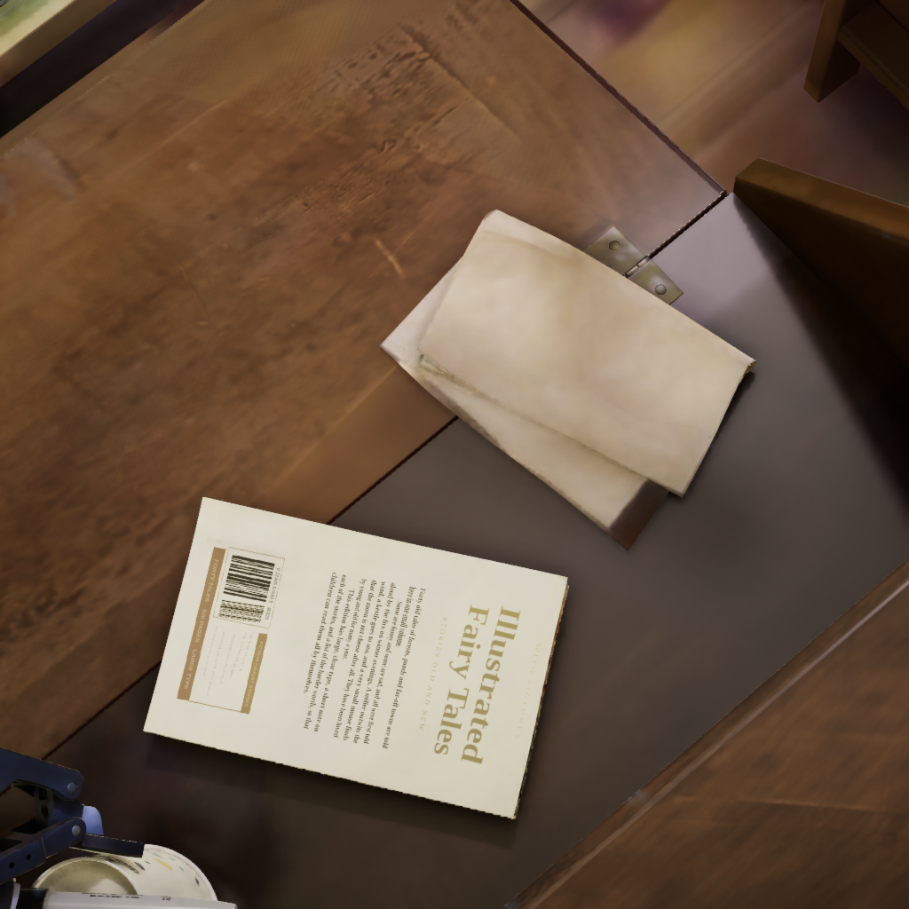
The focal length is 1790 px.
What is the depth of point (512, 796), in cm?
91.4
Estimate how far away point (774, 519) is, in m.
0.962
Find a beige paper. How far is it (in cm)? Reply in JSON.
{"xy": [594, 399], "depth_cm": 98.5}
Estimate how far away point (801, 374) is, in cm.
98.3
